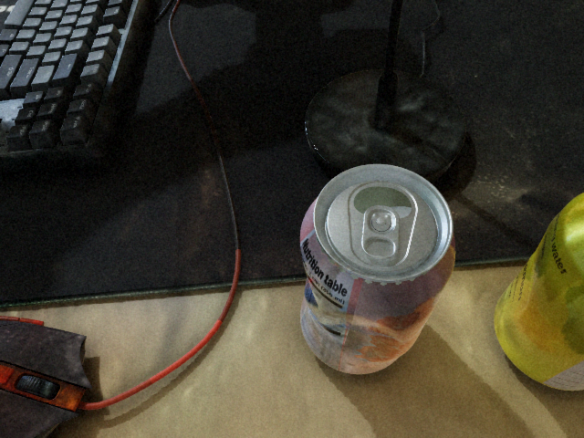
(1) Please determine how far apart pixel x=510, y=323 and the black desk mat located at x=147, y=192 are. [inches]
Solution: 10.2
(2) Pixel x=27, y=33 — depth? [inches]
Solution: 16.2
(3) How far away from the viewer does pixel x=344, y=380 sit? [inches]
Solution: 10.1
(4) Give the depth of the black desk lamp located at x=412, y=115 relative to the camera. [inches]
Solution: 13.4
